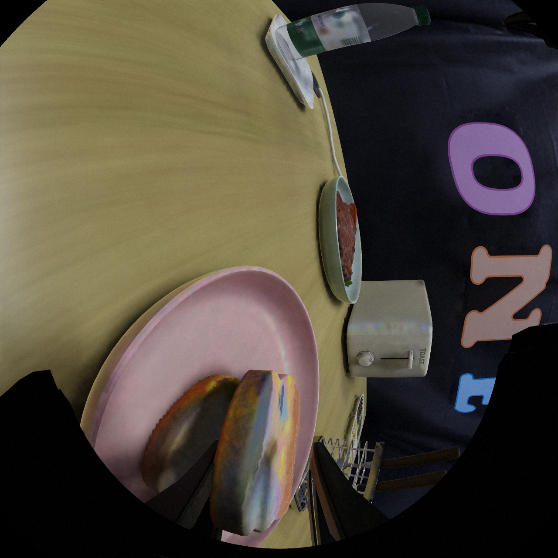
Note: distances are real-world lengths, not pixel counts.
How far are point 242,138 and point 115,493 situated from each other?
20.9cm

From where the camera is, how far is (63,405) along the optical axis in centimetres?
1.0

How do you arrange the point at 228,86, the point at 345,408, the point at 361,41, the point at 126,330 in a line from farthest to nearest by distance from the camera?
the point at 345,408 > the point at 361,41 > the point at 228,86 > the point at 126,330

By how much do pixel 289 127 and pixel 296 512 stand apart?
507mm

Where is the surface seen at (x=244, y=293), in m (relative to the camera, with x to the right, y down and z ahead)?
(-0.022, 0.009, 0.159)

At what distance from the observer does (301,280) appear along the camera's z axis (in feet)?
0.880

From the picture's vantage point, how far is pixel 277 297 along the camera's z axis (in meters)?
0.179

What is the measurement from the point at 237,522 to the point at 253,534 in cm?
12.5

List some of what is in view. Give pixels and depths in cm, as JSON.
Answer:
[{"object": "bread slice", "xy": [252, 498], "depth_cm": 7.3}, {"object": "white square dish", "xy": [299, 80], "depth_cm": 30.5}, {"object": "white toaster", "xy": [372, 345], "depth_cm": 40.1}, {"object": "clear water bottle", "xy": [319, 41], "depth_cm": 22.4}]

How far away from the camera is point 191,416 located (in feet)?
0.326

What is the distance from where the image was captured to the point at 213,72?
139 millimetres

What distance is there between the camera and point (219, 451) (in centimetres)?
7.5

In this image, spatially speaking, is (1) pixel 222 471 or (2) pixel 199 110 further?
(2) pixel 199 110

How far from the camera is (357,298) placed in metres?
0.419

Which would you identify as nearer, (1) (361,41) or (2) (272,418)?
(2) (272,418)

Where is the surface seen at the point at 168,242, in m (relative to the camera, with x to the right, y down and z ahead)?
(-0.055, -0.018, 0.116)

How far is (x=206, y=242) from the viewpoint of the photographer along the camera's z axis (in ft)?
0.464

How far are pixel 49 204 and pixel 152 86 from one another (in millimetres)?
87
